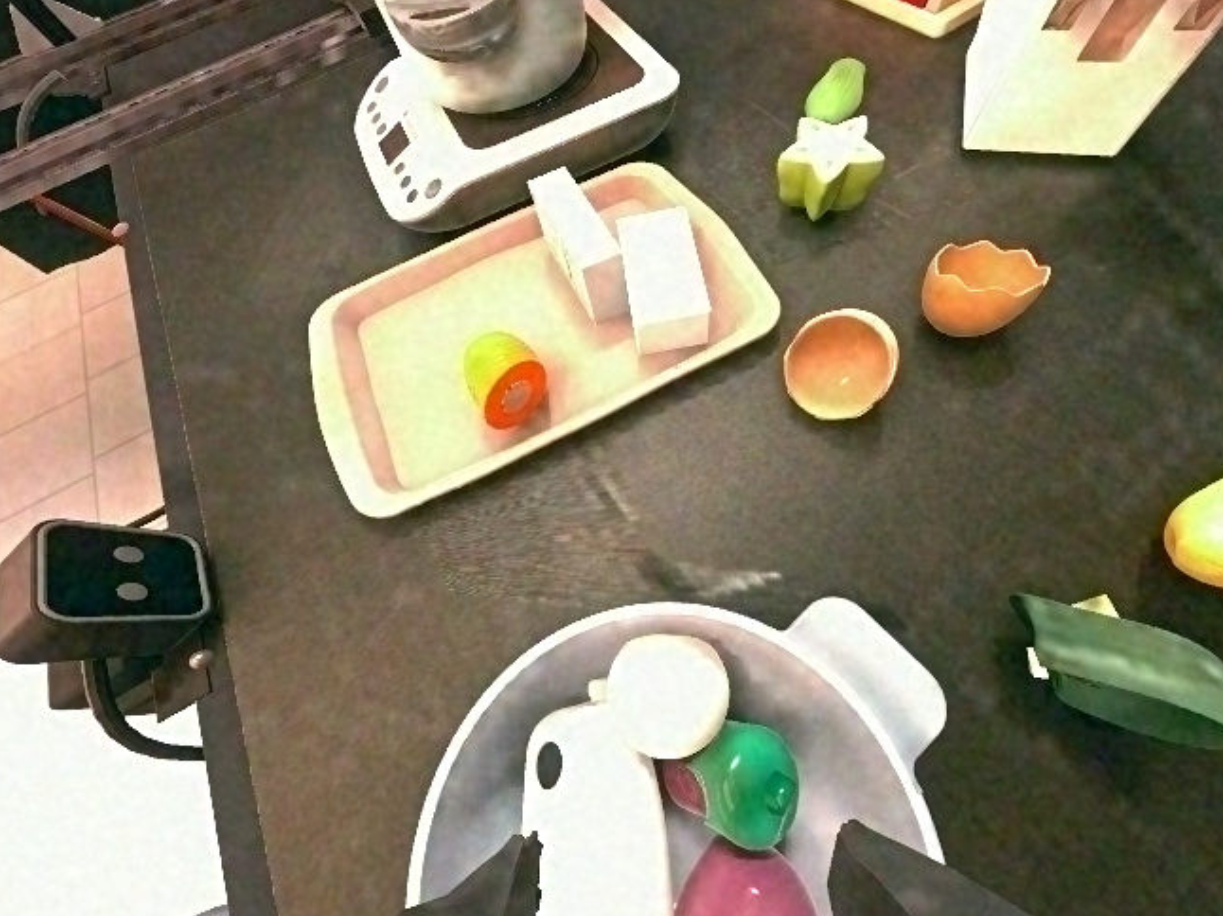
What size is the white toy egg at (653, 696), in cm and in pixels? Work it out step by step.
Physical size: about 3.5 cm
Opposite edges: (607, 696), (728, 696)
Size in the image = 728 - 607 = 121 px
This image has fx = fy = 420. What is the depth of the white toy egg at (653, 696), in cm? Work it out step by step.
Depth = focal length * physical size / size in the image = 420 * 3.5 / 121 = 12.1 cm
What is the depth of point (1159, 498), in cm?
16.4
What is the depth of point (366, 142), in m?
0.271
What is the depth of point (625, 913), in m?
0.111
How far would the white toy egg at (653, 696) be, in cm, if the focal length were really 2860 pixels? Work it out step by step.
Depth = focal length * physical size / size in the image = 2860 * 3.5 / 121 = 82.7 cm
